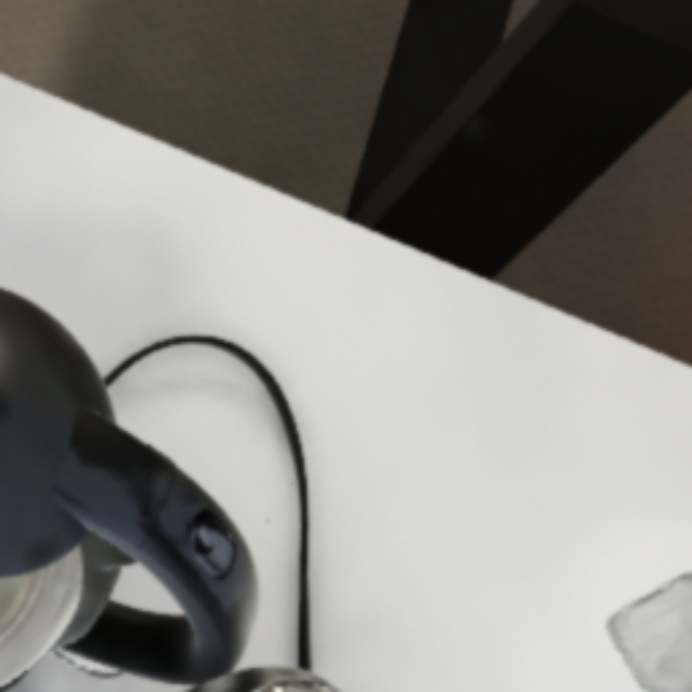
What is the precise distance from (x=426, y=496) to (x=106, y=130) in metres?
0.235

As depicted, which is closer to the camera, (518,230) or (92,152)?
(92,152)

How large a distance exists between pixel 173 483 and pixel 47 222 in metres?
0.285

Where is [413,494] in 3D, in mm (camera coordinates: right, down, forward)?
(32, 71, 1215)

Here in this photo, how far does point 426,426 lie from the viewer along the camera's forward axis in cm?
123.1

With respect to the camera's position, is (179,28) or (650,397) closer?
(650,397)

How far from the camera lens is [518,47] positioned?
1.640 meters

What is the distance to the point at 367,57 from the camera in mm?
2195

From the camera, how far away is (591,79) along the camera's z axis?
1.615 meters

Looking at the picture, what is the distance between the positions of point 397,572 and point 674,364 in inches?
7.73

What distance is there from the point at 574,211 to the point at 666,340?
5.38 inches

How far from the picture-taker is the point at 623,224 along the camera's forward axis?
222.7 centimetres

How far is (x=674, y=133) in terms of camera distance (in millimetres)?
2281

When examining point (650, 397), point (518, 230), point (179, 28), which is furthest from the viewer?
point (179, 28)

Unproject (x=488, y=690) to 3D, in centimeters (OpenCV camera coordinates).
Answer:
(6.7, 16.2, 119.3)

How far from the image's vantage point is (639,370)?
1.285 m

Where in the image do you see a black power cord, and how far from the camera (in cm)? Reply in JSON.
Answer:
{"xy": [297, 456], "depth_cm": 119.2}

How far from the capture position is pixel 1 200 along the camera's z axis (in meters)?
1.193
